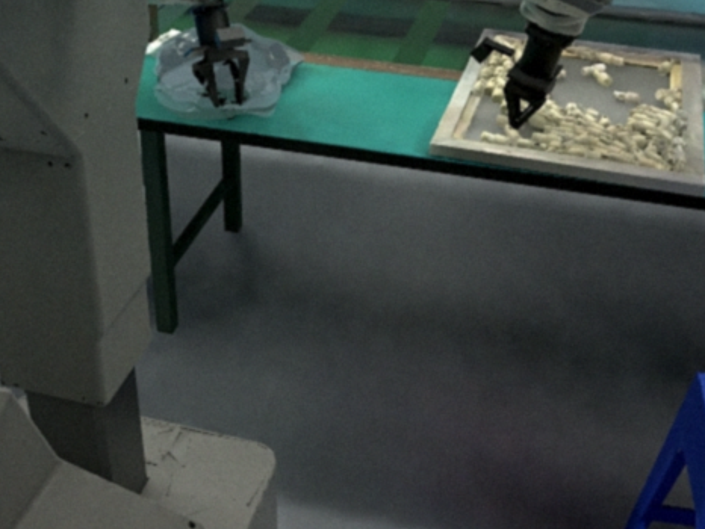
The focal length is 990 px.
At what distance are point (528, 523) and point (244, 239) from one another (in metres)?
1.121

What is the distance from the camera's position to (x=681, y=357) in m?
2.299

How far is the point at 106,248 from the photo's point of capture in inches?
48.62

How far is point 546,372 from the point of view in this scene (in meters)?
2.238

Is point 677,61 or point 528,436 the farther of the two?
point 528,436

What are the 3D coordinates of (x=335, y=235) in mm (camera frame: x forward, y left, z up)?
(2676, 47, 81)

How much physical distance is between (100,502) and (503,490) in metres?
0.890

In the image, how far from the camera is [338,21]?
202.3 cm

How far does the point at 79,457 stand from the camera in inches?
56.74

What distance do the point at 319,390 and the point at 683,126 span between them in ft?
3.163

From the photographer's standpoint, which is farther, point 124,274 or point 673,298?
point 673,298

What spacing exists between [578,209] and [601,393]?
30.85 inches

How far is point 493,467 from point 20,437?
1.061 meters

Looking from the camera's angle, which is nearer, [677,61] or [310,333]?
[677,61]

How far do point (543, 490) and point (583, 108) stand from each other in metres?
0.757

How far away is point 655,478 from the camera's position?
1653mm

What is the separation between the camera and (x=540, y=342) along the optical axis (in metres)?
2.326

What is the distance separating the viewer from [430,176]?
296.2cm

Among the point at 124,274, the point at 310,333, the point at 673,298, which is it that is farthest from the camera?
the point at 673,298

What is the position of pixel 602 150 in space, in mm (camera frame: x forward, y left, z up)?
(1522, -384, 176)

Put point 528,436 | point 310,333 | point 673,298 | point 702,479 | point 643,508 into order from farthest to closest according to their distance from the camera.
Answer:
point 673,298, point 310,333, point 528,436, point 643,508, point 702,479

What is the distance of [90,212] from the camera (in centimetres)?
117.3

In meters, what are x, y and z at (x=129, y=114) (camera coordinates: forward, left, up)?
(1.229, 0.282, 0.190)
